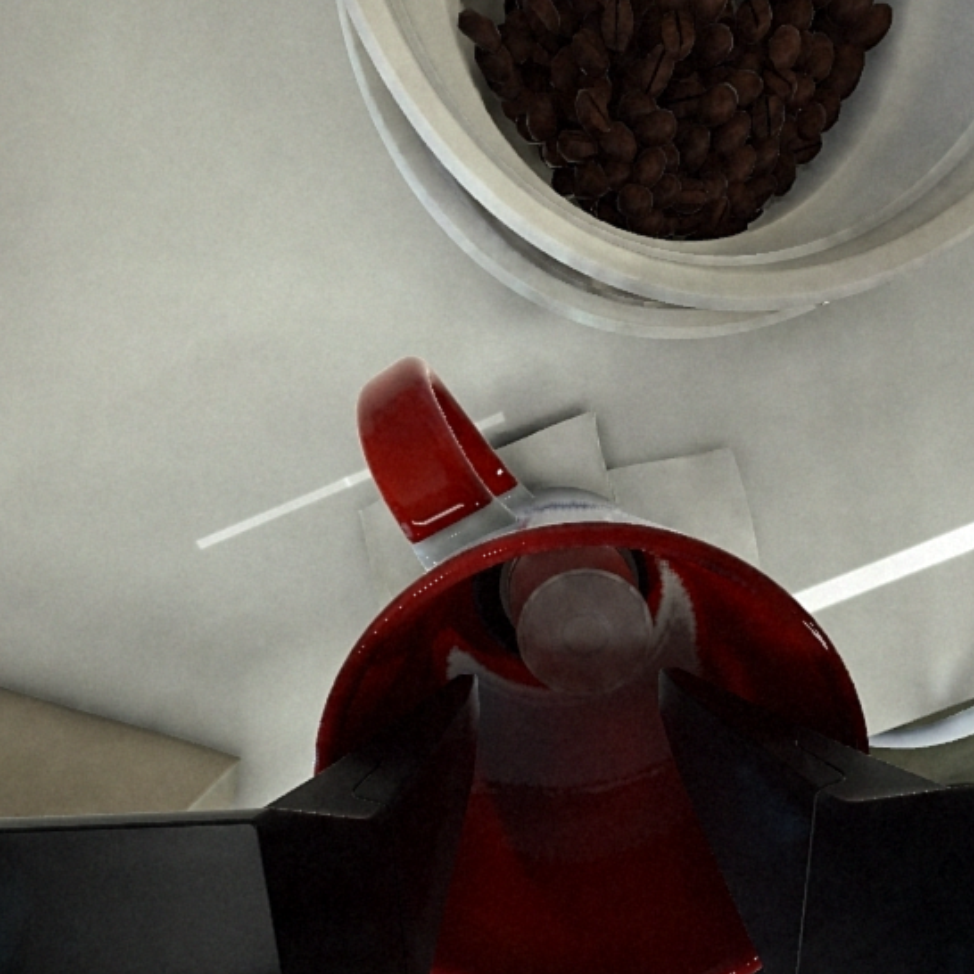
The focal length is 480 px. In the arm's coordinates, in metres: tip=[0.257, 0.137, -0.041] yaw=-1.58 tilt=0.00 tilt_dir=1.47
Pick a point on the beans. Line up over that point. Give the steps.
Beans: pixel (662, 204)
Spot straight below the gripper: (562, 652)
Gap right in the picture: about 0.028 m
Gap up in the picture: about 0.114 m
Picture right, in the arm's axes = (cos(yaw), sin(yaw)) = (cos(-1.58), sin(-1.58)) = (-0.009, -1.000)
Picture up, in the arm's axes = (-sin(yaw), cos(yaw)) = (1.000, -0.009)
Move = gap right * picture right + gap up * picture up = 0.028 * (-0.009, -1.000) + 0.114 * (1.000, -0.009) = (0.114, -0.029) m
Target = tip + move = (0.257, 0.137) + (0.114, -0.029) = (0.371, 0.108) m
Distance to move = sqrt(0.114^2 + (-0.029)^2) = 0.118 m
Lined up already (within 0.02 m)? 0.118 >= 0.02, so no
